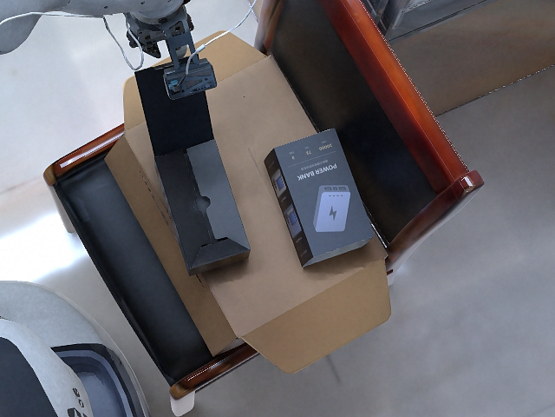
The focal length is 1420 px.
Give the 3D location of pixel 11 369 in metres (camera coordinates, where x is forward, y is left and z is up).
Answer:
(1.245, 0.232, -0.141)

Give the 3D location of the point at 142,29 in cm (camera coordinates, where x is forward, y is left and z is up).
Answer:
(192.0, 18.2, 24.0)

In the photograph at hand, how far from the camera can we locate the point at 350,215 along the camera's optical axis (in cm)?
213.2

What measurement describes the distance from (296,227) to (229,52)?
1.037 ft

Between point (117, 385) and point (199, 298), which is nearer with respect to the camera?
point (199, 298)

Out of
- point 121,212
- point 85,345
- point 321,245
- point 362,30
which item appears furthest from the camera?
point 85,345

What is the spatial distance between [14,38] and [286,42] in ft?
2.307

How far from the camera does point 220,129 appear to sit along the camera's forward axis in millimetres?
2220

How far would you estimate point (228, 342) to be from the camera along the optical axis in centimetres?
218.1

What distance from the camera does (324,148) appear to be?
2150 millimetres

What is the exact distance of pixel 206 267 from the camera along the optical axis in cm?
213.4

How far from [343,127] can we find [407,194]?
16.4cm

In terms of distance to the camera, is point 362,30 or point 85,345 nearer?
point 362,30

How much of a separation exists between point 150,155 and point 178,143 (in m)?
0.091

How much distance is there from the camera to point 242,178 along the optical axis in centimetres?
220.6

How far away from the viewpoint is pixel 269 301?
2169 mm

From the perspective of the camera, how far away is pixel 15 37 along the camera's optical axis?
1.543m

